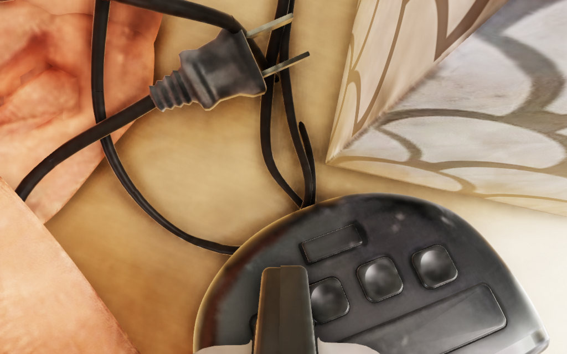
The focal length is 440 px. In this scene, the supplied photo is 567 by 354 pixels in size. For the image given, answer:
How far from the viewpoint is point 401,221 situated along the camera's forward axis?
0.121 meters

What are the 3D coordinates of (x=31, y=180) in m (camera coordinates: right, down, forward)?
(-0.075, 0.001, 0.129)

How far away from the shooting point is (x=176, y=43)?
0.524 feet

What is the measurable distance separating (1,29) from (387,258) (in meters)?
0.121

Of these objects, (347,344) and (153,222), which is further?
(153,222)

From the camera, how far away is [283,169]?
157 millimetres

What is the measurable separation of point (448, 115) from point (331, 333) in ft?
0.198

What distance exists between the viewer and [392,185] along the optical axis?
0.160m

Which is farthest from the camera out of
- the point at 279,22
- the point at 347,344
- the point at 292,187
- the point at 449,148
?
the point at 292,187

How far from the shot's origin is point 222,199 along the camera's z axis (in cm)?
15.4

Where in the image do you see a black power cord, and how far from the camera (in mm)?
(230, 52), 130 mm

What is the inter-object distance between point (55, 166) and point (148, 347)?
66 millimetres

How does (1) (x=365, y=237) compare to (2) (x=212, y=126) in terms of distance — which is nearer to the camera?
(1) (x=365, y=237)

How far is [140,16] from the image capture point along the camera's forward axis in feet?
0.469

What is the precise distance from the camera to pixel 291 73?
16.2 cm

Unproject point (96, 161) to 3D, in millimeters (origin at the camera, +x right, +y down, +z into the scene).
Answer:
(-61, -5, 141)

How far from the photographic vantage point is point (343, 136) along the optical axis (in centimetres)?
13.4
